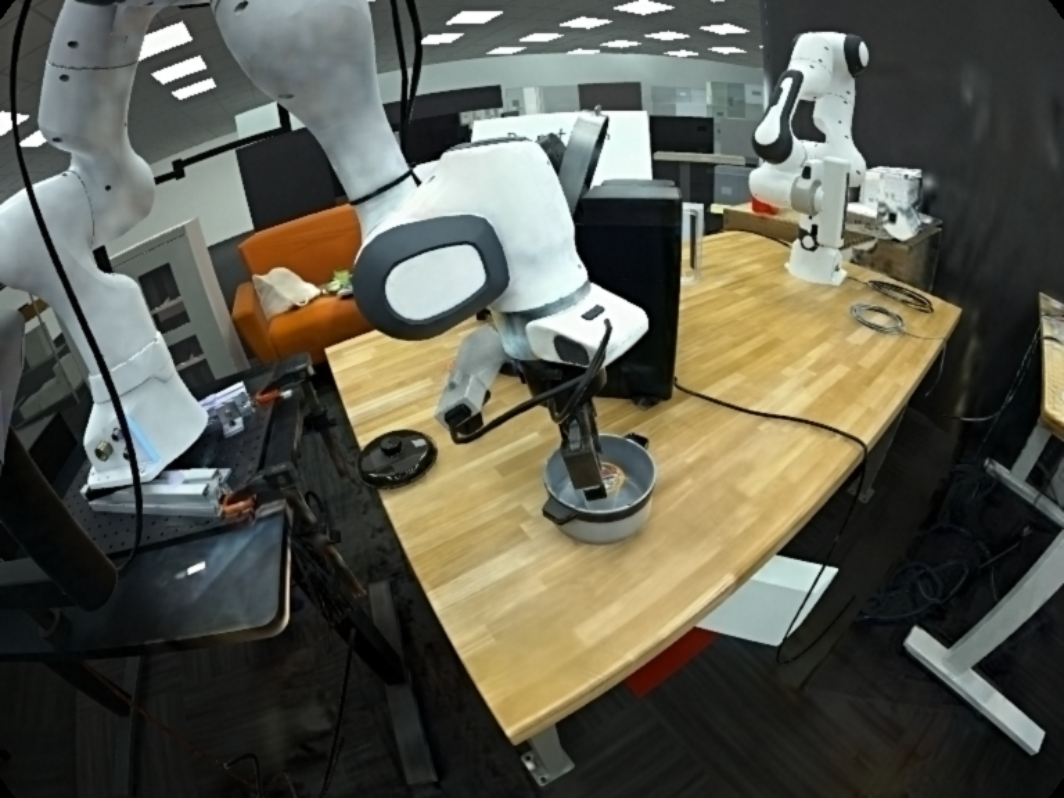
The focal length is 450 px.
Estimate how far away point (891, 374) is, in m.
0.670
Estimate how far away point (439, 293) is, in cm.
29.5
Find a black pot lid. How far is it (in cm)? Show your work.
Pixel: (402, 459)
Edge pixels: (356, 472), (436, 445)
Span in the image = √((436 - 356)² + (472 - 445)²) = 84 px
Real span ≈ 12.1 cm
Depth = focal length × real span / span in the image = 450 × 12.1 / 84 = 64.8 cm
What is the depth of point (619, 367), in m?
0.659
